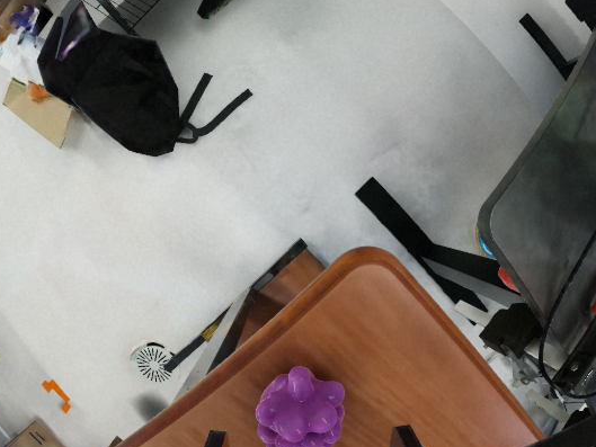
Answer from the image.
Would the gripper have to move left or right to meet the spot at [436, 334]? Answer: right
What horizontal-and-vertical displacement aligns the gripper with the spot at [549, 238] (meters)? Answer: right by 0.20 m / up by 0.08 m
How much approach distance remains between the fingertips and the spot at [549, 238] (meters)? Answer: 0.07 m
